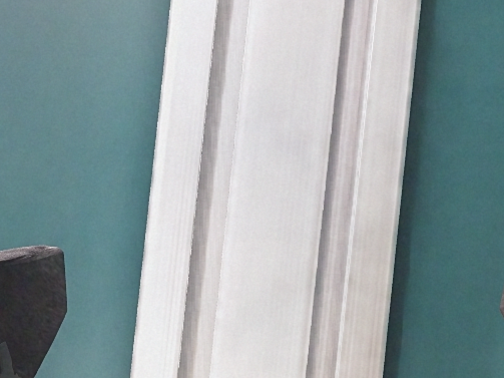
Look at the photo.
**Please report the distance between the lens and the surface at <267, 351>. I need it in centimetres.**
17

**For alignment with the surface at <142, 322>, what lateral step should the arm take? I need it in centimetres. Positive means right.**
-3

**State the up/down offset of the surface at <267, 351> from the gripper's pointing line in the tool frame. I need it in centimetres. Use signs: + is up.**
-4

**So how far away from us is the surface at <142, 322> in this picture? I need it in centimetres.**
17

